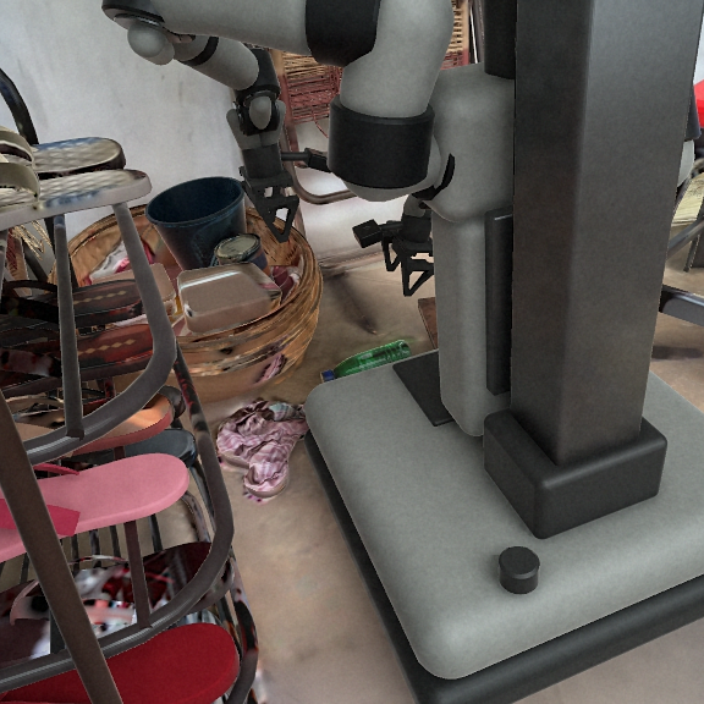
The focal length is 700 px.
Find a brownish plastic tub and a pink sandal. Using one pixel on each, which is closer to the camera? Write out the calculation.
Brownish plastic tub: pixel (234, 304), depth ≈ 120.5 cm
Pink sandal: pixel (131, 494), depth ≈ 60.4 cm
Comparison: 60.4 < 120.5
Closer: pink sandal
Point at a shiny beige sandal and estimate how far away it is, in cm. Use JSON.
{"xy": [4, 198], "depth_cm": 67.5}
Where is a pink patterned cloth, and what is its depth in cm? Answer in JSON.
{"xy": [268, 436], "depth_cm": 120.7}
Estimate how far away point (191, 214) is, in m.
1.505
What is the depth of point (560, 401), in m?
0.668
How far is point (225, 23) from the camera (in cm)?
61.5
